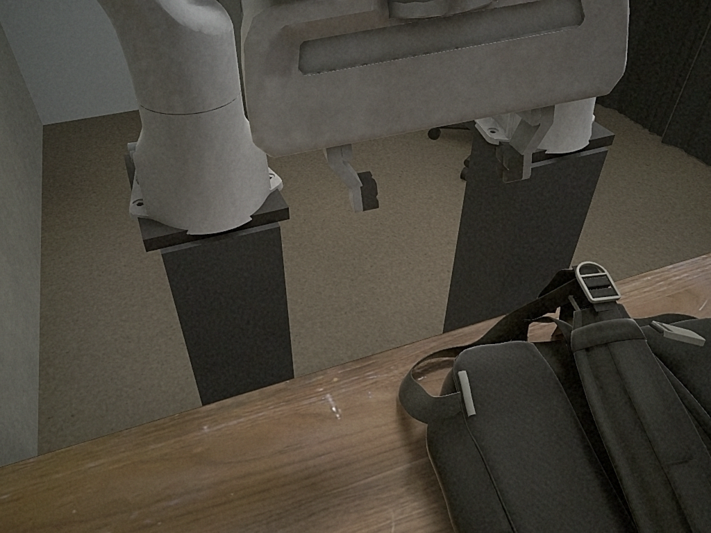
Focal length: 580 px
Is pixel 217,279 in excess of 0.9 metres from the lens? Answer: No.
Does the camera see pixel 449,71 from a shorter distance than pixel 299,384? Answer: Yes.
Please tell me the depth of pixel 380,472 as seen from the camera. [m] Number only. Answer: 0.448
